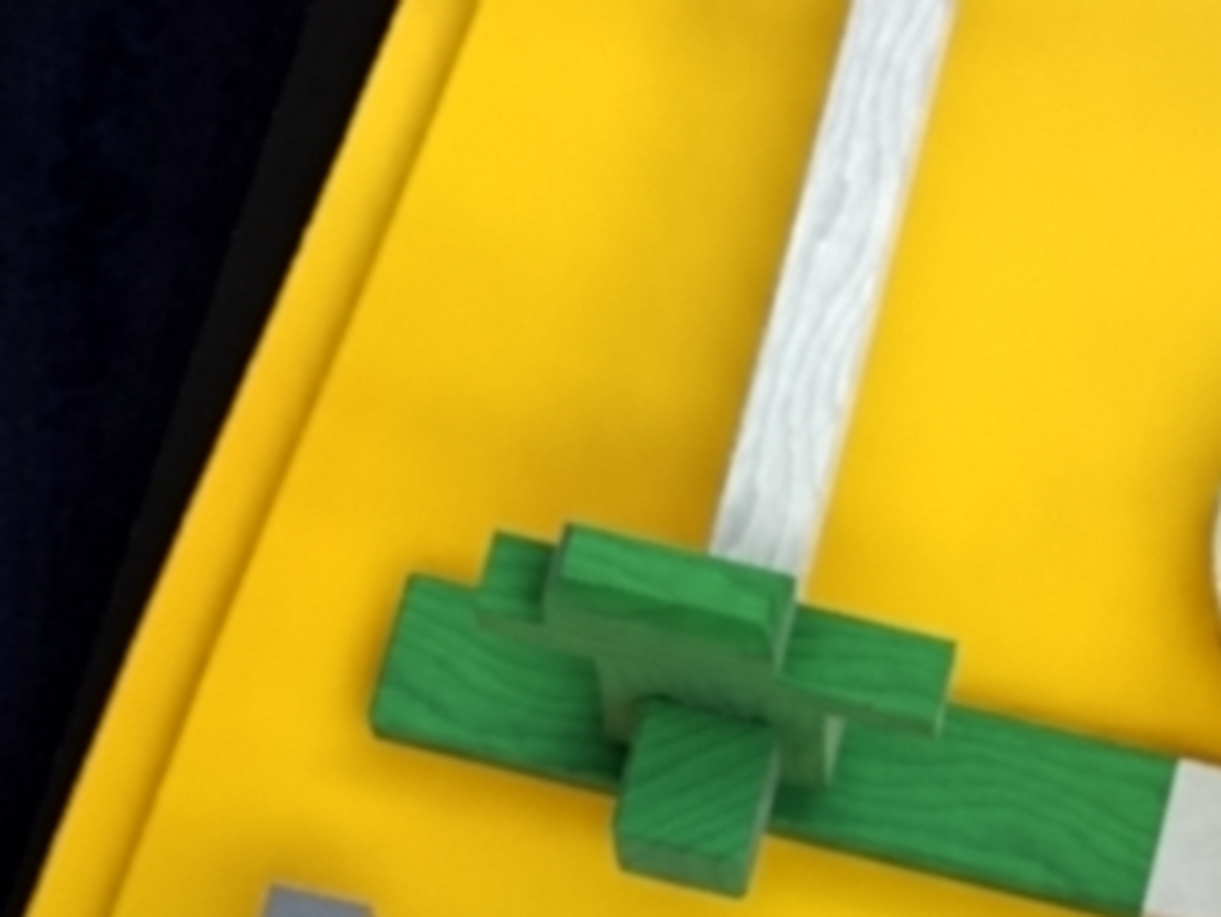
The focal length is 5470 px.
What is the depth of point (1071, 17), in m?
1.125
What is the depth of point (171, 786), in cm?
108.0
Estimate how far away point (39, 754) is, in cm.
120.5
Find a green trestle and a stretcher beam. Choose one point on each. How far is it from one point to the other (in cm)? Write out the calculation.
Green trestle: at (847, 729), depth ~ 106.6 cm
Stretcher beam: at (899, 91), depth ~ 106.2 cm
Offset across the image ~ 12.4 cm
Depth offset = 106.6 - 106.2 = 0.4 cm
Straight-line distance = sqrt(offset across the image**2 + depth offset**2) = sqrt(12.4**2 + 0.4**2) = 12.4 cm
